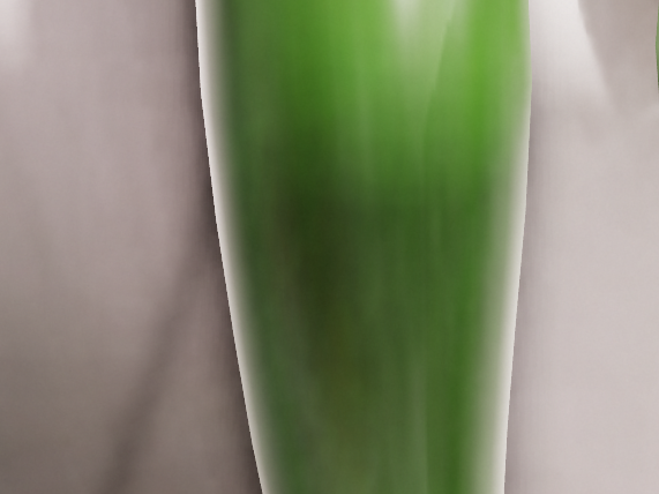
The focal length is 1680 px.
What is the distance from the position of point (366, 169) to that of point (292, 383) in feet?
0.049

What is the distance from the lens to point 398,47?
0.080m

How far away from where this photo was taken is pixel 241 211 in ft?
0.285

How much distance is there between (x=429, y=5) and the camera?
3.14 inches

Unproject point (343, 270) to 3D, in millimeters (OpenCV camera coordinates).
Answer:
(1, 1, 85)

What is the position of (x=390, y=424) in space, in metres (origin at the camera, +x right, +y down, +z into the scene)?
(0.003, 0.010, 0.091)

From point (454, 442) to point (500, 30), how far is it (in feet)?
0.080

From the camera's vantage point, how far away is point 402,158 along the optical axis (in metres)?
0.082

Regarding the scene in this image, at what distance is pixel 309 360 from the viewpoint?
3.51 inches

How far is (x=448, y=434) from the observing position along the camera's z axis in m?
0.093

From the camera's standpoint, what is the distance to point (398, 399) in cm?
9.0

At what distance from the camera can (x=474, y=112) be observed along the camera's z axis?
0.083 metres

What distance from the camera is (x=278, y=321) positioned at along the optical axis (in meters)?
0.089

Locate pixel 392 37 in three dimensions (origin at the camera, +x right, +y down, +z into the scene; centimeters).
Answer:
(0.3, -1.0, 8.0)
